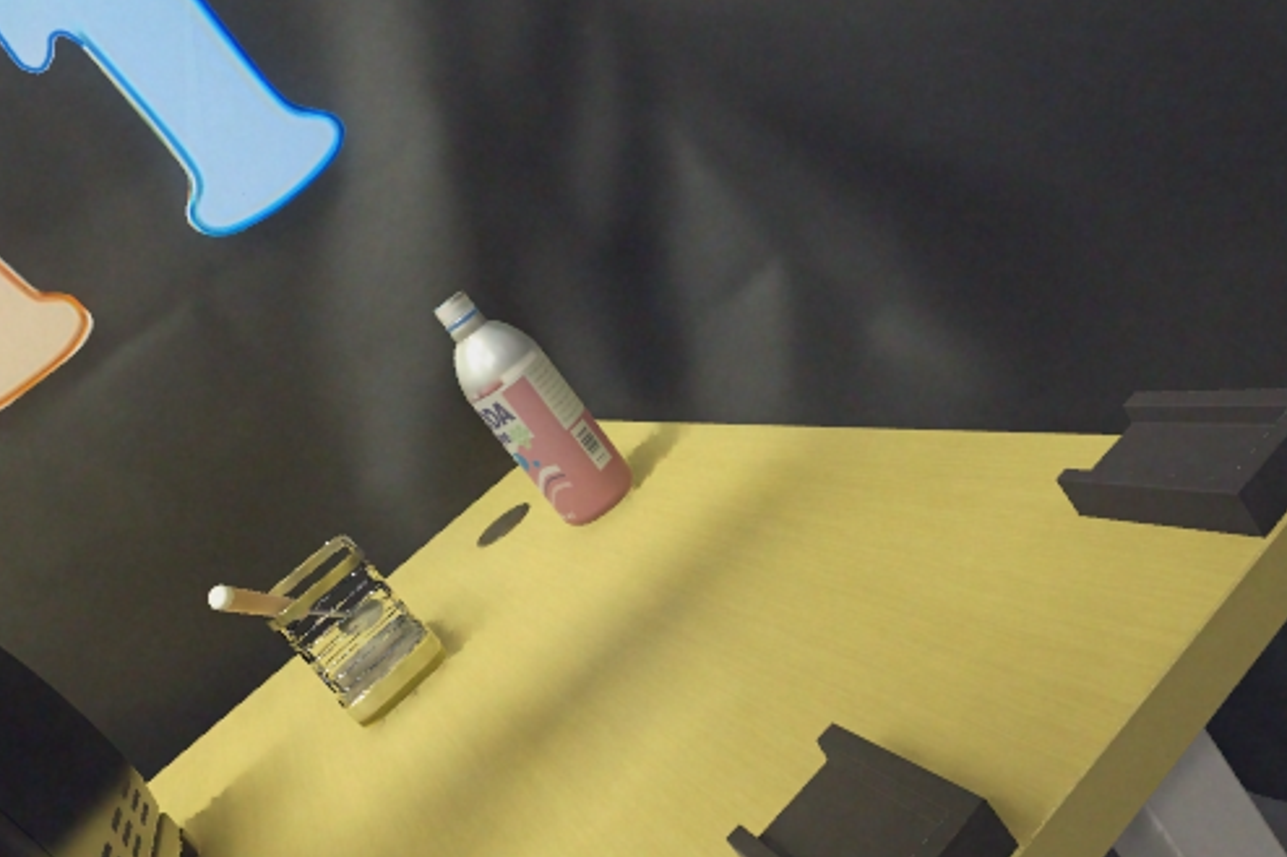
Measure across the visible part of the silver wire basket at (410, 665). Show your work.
Actual size ≈ 7.8 cm
Opposite edges: (312, 667), (395, 594)
Size in the image = √((395 - 312)² + (667 - 594)²) = 111 px
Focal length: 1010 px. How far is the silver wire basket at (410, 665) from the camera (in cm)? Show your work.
Distance from the camera = focal length · actual size / size in the image = 1010 · 7.8 / 111 = 71.0 cm
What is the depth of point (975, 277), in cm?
105.6
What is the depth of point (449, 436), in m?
1.02
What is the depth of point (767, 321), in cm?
115.9
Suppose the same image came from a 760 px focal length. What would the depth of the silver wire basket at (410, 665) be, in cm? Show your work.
Distance from the camera = focal length · actual size / size in the image = 760 · 7.8 / 111 = 53.4 cm
